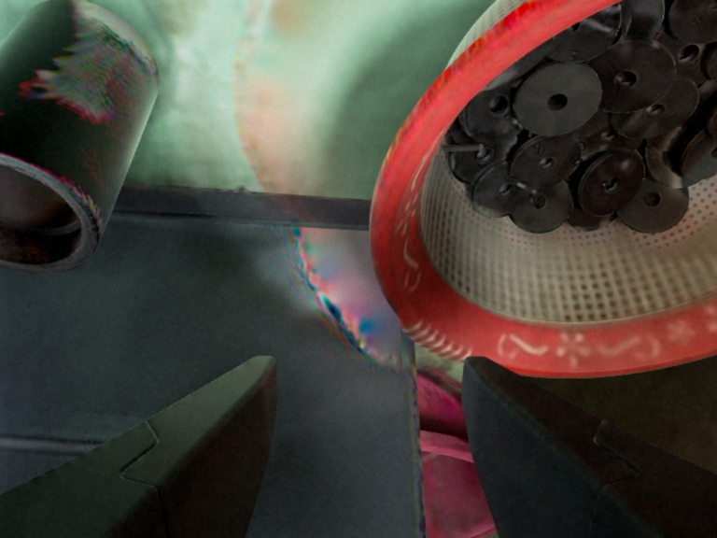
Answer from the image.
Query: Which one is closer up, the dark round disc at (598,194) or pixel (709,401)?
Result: the dark round disc at (598,194)
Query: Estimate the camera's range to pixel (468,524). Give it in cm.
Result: roughly 48.0 cm
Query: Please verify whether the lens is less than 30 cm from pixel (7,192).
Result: yes
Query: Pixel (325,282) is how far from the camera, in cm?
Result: roughly 27.8 cm
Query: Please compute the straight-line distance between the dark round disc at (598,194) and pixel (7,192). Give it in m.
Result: roughly 0.232 m
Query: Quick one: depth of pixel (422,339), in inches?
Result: roughly 9.0 in
